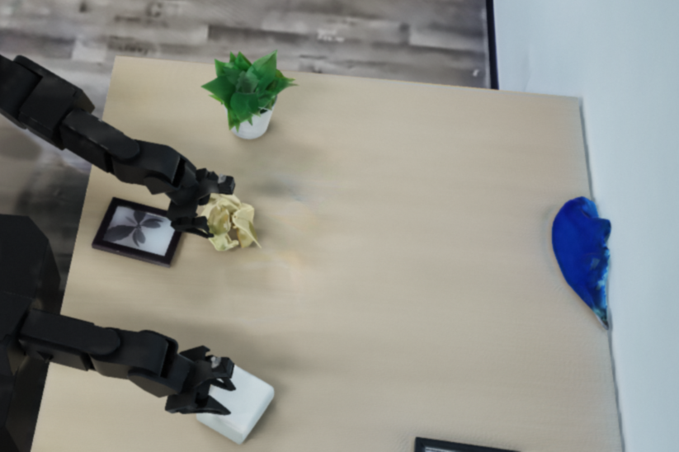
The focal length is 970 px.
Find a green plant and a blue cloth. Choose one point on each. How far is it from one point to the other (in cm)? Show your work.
Green plant: pixel (238, 84), depth ≈ 190.2 cm
Blue cloth: pixel (588, 266), depth ≈ 185.1 cm
Difference across the image ≈ 76.3 cm
Depth difference = 190.2 − 185.1 = 5.1 cm
Distance = √(difference across the image² + depth difference²) = √(76.3² + 5.1²) = 76.5 cm
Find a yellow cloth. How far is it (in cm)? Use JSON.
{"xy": [217, 206], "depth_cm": 176.8}
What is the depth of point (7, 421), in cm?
216.4
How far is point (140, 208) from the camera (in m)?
1.862
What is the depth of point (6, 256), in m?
2.364
